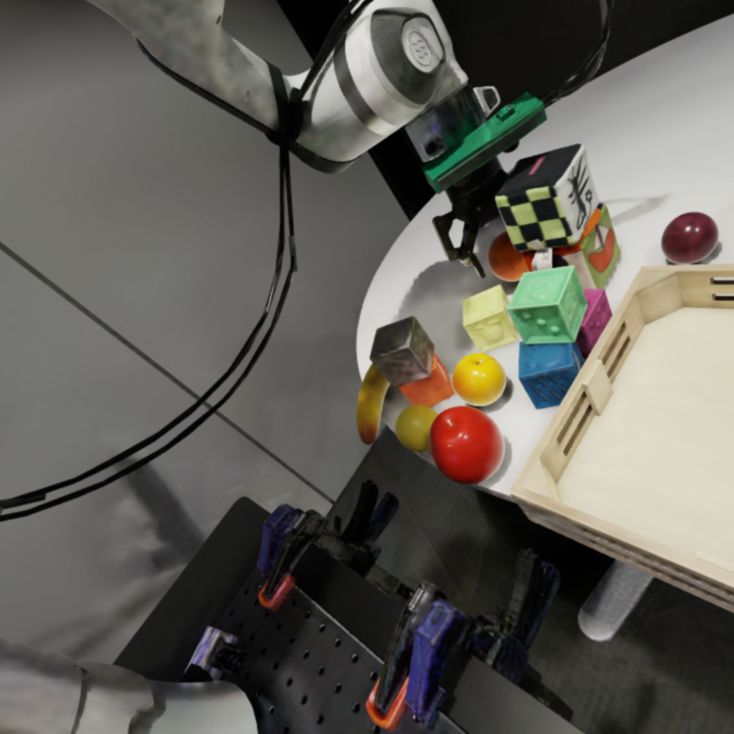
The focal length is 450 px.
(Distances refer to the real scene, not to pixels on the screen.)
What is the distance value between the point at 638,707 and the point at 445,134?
1.043 metres

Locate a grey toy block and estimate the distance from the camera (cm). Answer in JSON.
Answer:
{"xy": [392, 343], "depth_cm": 52.6}

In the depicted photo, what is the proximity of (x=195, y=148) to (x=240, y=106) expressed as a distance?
2.953 feet

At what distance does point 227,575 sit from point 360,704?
0.895 ft

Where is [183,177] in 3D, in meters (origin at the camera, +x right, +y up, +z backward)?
(-0.463, 0.480, -1.222)

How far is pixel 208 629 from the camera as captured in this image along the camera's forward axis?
470mm

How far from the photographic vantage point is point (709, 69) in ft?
2.419

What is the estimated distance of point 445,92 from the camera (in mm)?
511

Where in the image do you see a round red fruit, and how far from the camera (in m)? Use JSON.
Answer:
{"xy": [482, 448], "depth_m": 0.423}

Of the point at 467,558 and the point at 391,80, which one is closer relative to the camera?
the point at 391,80

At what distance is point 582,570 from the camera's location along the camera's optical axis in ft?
3.326

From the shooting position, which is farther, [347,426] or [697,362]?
[347,426]

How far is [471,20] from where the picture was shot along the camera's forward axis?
1.228 m

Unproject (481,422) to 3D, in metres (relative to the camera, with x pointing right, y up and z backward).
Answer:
(0.112, -0.055, -0.432)

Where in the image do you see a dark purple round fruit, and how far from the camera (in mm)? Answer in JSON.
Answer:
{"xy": [679, 246], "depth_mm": 473}

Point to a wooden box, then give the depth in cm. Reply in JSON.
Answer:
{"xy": [717, 494], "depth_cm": 32.4}

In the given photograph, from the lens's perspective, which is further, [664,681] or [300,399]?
[300,399]

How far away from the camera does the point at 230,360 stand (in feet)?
4.383

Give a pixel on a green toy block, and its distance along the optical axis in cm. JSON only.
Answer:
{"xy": [557, 298], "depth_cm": 42.0}

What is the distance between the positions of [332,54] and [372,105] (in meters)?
0.065

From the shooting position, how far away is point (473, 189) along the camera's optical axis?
563mm

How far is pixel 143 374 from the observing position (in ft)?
3.919

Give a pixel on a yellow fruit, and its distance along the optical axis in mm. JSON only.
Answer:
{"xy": [487, 374], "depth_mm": 487}
